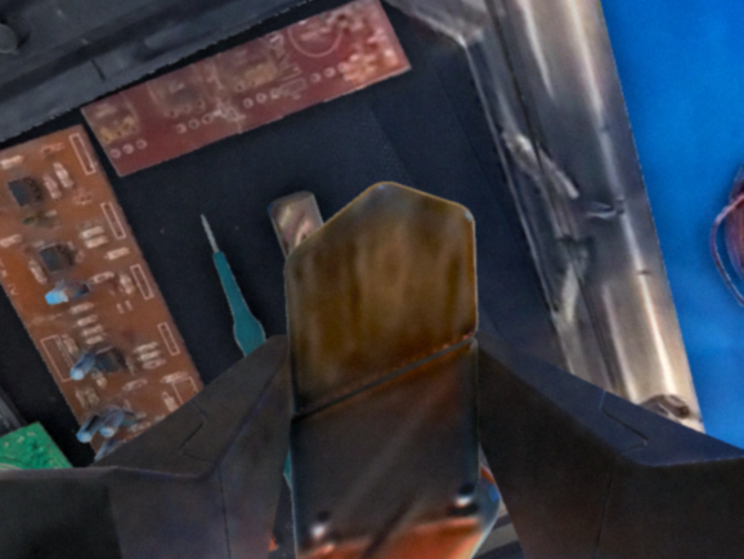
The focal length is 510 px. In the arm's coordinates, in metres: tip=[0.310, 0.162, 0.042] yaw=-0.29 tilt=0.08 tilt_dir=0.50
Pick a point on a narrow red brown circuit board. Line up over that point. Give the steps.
Narrow red brown circuit board: pixel (219, 93)
Spot straight below the gripper: (337, 250)
Offset right in the picture ~ -0.040 m
Offset up in the picture ~ 0.058 m
Picture right, in the arm's axes = (cos(yaw), sin(yaw)) = (cos(-0.29), sin(-0.29)) = (0.958, -0.286)
Picture up, in the arm's axes = (-sin(yaw), cos(yaw)) = (0.286, 0.958)
Move = offset right * picture right + offset up * picture up = -0.040 * (0.958, -0.286) + 0.058 * (0.286, 0.958) = (-0.022, 0.067) m
New position = tip + move = (0.310, 0.162) + (-0.022, 0.067) = (0.288, 0.229) m
Length of the move = sqrt((-0.022)**2 + 0.067**2) = 0.071 m
Lined up to begin with (within 0.02 m)? 0.071 >= 0.02, so no
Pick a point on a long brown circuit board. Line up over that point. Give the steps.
Long brown circuit board: pixel (99, 300)
Spot straight below the gripper: (337, 250)
Offset right in the picture ~ -0.091 m
Offset up in the picture ~ -0.016 m
Picture right, in the arm's axes = (cos(yaw), sin(yaw)) = (cos(-0.29), sin(-0.29)) = (0.958, -0.286)
Picture up, in the arm's axes = (-sin(yaw), cos(yaw)) = (0.286, 0.958)
Move = offset right * picture right + offset up * picture up = -0.091 * (0.958, -0.286) + (-0.016) * (0.286, 0.958) = (-0.092, 0.011) m
New position = tip + move = (0.310, 0.162) + (-0.092, 0.011) = (0.218, 0.173) m
Length of the move = sqrt((-0.092)**2 + 0.011**2) = 0.093 m
Lined up to begin with (within 0.02 m)? 0.093 >= 0.02, so no
